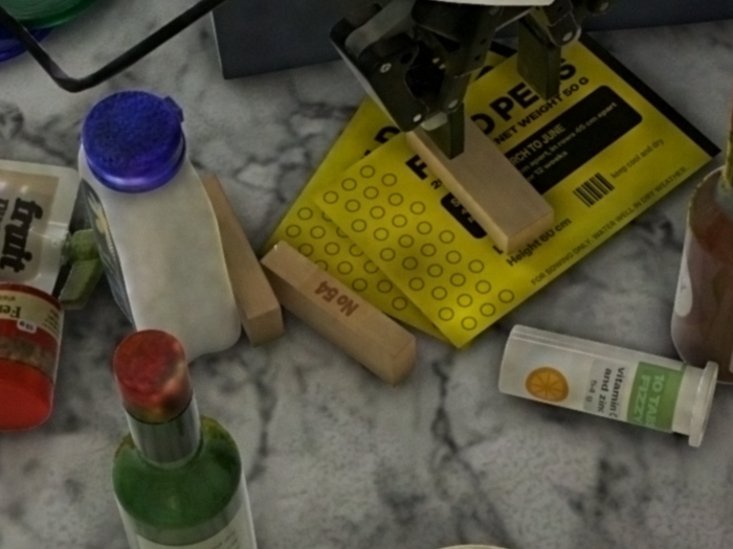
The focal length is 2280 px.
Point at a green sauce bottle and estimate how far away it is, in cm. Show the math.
Pixel: (172, 528)
Edges: (116, 499), (244, 475)
Apparent size = sqrt((244 - 116)**2 + (499 - 475)**2) = 130 px
Actual size ~ 4.8 cm
Depth = focal length * actual size / apparent size = 2280 * 4.8 / 130 = 84.2 cm
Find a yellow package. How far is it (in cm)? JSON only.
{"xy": [638, 136], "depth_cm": 102.2}
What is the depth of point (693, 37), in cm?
105.8
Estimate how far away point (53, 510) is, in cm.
94.6
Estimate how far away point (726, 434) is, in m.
0.95
